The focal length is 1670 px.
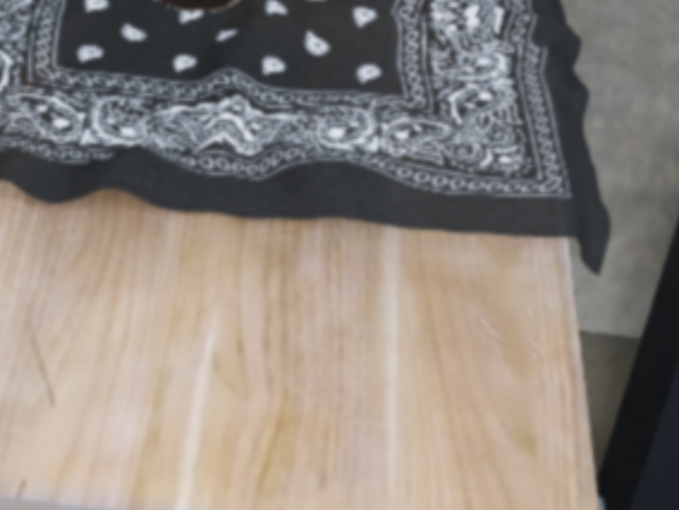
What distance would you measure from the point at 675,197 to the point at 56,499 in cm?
151.2

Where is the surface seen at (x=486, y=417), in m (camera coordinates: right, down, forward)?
(0.082, 0.091, 0.937)

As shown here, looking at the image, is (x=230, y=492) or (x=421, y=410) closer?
(x=230, y=492)

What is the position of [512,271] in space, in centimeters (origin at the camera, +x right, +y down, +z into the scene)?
(10.8, 1.0, 104.4)

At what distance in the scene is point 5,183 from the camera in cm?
105.3

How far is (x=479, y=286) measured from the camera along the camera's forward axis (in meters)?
1.029

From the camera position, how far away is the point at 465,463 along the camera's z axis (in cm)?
90.7

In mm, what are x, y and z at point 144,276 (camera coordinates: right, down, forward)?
(-117, 13, 998)

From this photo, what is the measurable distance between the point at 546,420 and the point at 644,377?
89.4 cm

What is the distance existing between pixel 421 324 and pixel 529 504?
14.8 cm

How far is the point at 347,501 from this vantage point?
34.42 inches

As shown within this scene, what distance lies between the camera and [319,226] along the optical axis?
105.7 centimetres

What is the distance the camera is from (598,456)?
2188mm

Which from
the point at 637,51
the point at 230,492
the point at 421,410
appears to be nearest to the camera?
the point at 230,492

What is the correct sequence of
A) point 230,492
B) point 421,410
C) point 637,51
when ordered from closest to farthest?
point 230,492 → point 421,410 → point 637,51

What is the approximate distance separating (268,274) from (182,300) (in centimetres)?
6.0

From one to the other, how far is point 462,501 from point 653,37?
130.7 centimetres

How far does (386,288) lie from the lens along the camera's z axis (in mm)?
1016

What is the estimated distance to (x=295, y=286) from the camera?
3.306ft

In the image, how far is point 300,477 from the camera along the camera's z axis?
0.883 metres

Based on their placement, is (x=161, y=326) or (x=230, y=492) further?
(x=161, y=326)

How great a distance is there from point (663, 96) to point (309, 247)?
1195mm

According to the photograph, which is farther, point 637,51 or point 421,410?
point 637,51
